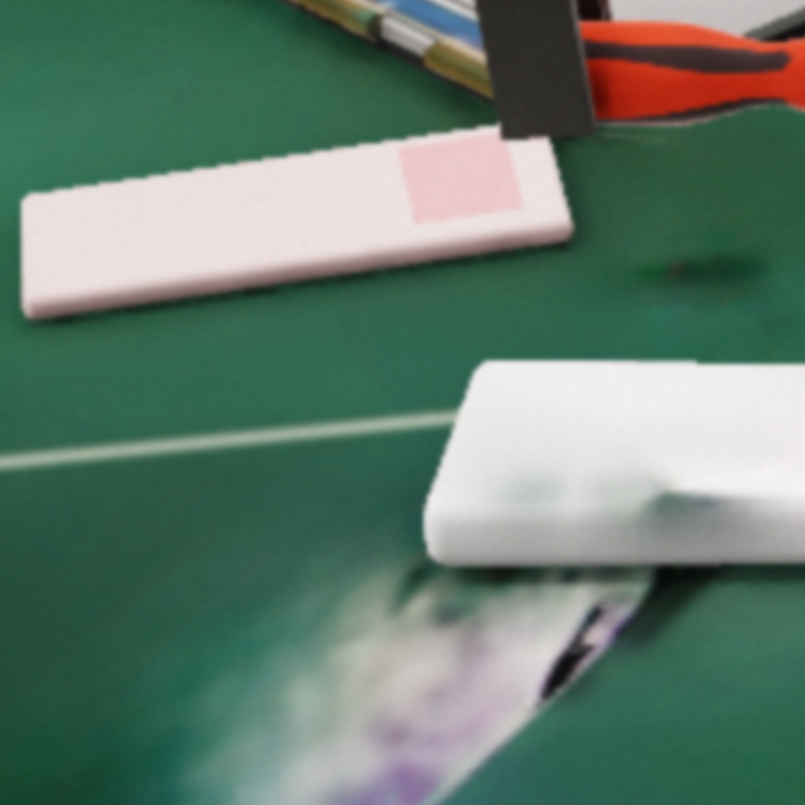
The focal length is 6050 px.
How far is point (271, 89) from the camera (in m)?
1.756
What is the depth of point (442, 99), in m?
1.746
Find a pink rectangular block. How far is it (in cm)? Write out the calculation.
Pixel: (250, 211)
Edges: (21, 259), (559, 179)
Apparent span = √((559 − 21)² + (259 − 179)²) = 544 px
Real span ≈ 15.0 cm
Depth = focal length × real span / apparent span = 6050 × 15.0 / 544 = 166.8 cm
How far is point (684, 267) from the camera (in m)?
1.647
